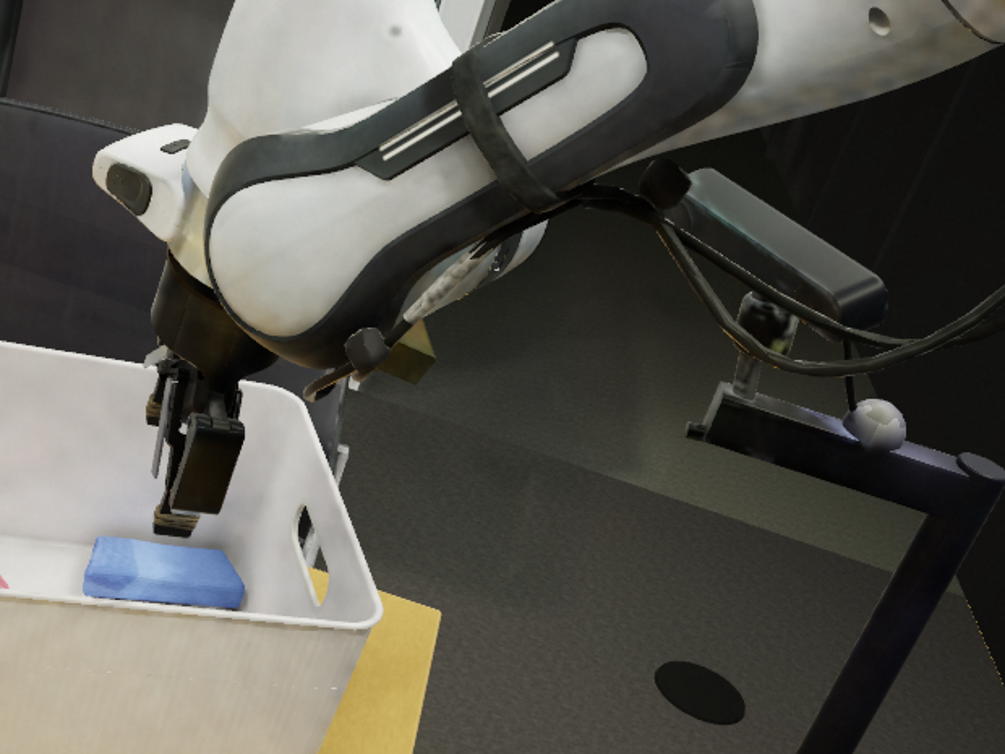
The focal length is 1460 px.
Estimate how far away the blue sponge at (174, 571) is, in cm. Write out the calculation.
Real size ≈ 11.0 cm
Opposite edges: (87, 565), (239, 577)
Apparent size = √((239 - 87)² + (577 - 565)²) = 152 px
Depth = focal length × real size / apparent size = 1460 × 11.0 / 152 = 105.7 cm
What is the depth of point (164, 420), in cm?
80.3
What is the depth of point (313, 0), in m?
0.640
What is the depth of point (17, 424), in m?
1.008
